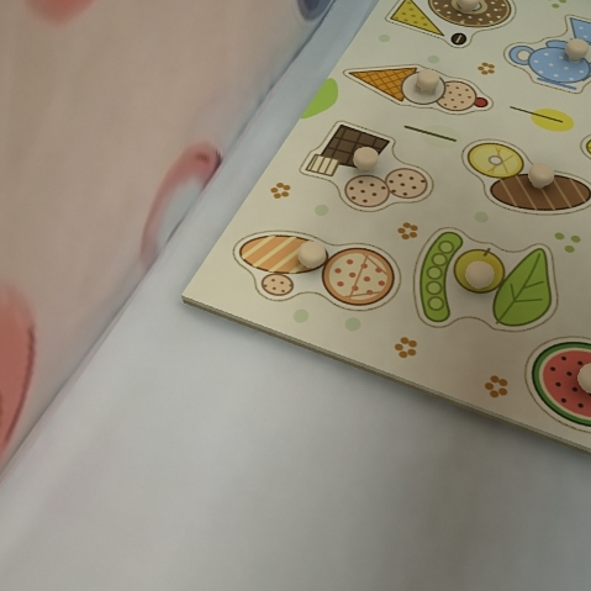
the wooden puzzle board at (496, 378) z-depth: 13.8 in
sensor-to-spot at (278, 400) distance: 13.8 in
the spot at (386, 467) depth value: 13.1 in
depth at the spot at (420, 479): 13.0 in
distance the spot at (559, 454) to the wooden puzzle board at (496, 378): 1.5 in
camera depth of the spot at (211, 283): 14.9 in
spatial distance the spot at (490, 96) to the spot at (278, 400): 8.1 in
